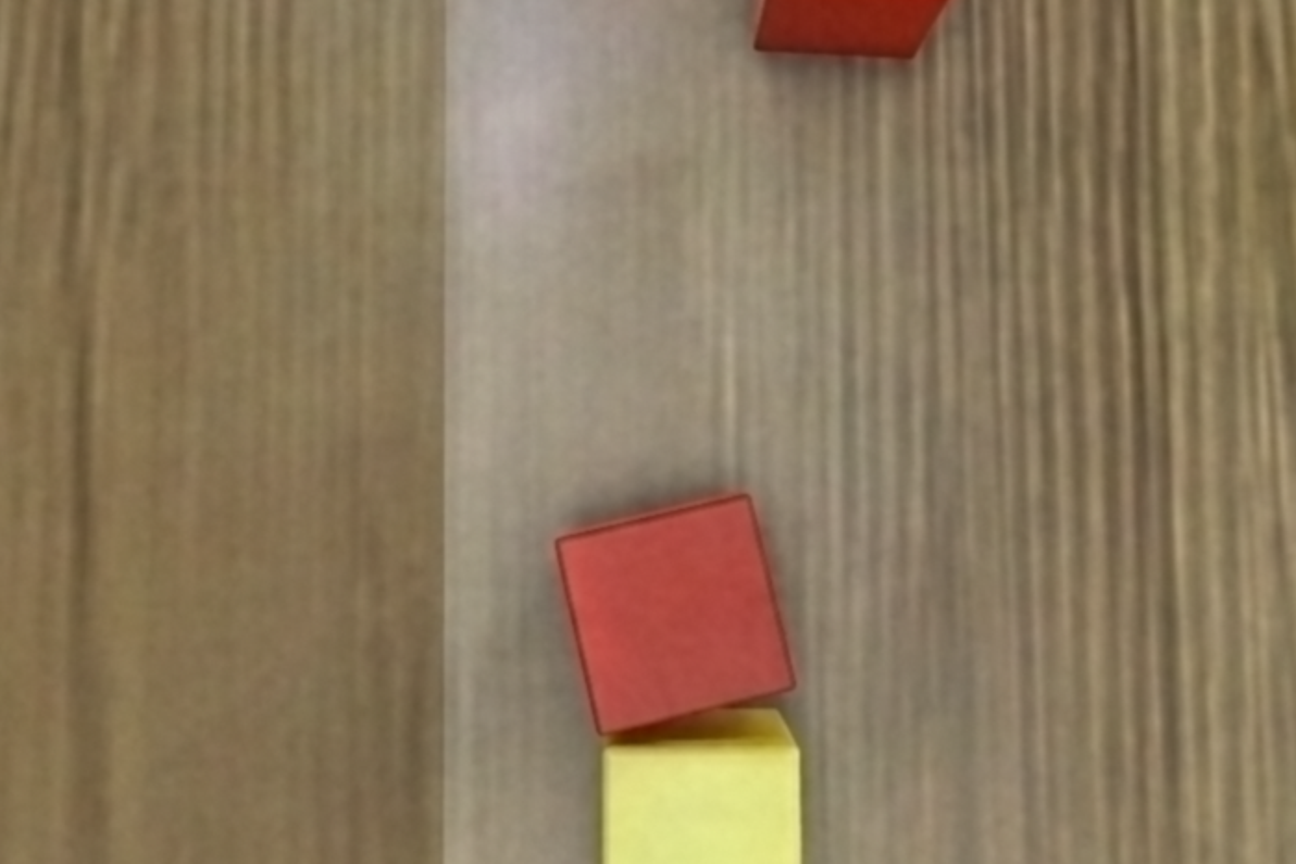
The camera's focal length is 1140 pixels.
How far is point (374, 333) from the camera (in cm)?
19.5
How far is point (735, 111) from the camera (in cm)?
19.9
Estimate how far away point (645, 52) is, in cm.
20.0
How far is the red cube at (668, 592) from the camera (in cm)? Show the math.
Physical span ≈ 2.9 cm
Opposite edges: (649, 512), (697, 712)
Span in the image = √((697 - 649)² + (712 - 512)²) = 206 px
Depth = focal length · physical span / span in the image = 1140 · 2.9 / 206 = 16.0 cm
